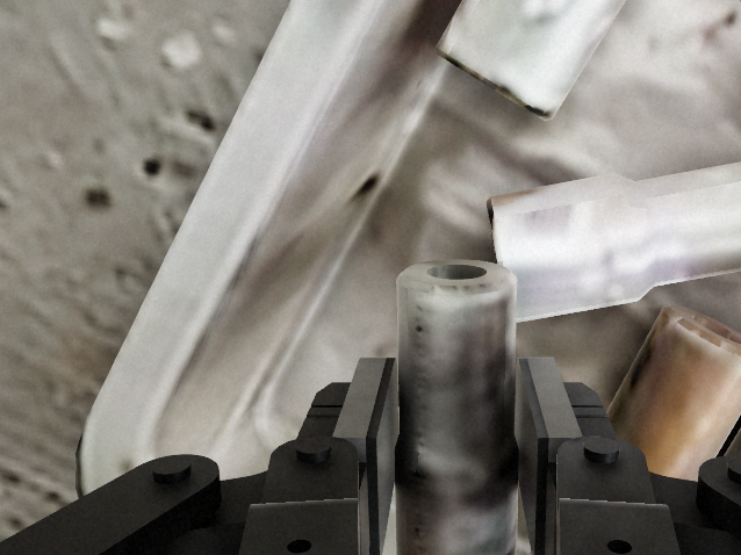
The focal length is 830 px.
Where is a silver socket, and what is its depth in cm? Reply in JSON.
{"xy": [434, 440], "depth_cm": 14.3}
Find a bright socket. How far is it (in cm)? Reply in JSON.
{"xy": [609, 261], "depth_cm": 15.7}
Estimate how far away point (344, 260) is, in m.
0.185
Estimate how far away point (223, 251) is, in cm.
15.6
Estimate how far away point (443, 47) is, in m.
0.154
